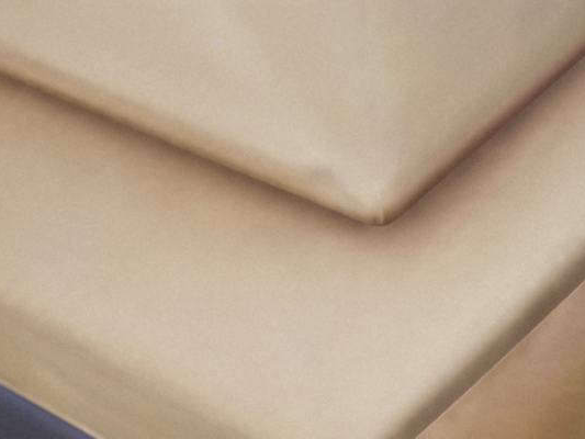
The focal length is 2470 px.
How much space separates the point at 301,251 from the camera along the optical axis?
1.691 ft

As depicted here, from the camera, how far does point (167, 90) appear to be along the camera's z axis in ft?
1.77

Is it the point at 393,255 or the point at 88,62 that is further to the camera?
the point at 88,62

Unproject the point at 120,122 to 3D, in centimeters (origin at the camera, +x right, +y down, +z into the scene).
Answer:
(-3.9, -2.2, 55.8)

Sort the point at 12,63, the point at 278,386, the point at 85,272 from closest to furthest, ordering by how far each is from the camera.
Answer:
the point at 278,386, the point at 85,272, the point at 12,63

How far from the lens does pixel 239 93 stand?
0.52 m

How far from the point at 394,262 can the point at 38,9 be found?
0.10m

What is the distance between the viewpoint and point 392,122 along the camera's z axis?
50.4 centimetres

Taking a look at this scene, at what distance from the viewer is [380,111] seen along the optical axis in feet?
1.64

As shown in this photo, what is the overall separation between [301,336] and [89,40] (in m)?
0.09

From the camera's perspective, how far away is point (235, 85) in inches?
20.53

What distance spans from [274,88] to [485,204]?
0.05 metres

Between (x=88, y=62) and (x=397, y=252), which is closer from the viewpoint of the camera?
(x=397, y=252)

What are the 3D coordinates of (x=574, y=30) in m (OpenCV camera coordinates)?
(0.063, -0.042, 0.547)

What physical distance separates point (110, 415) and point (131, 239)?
38mm

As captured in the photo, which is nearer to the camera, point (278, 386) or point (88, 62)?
point (278, 386)

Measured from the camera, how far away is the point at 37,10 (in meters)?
0.55

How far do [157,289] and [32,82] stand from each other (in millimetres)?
82

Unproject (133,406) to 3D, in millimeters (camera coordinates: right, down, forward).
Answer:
(-33, 39, 508)

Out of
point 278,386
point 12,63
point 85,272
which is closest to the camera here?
point 278,386

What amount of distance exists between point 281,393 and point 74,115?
0.11 meters

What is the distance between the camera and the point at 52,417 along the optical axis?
53.7 cm

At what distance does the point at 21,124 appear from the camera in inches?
22.14
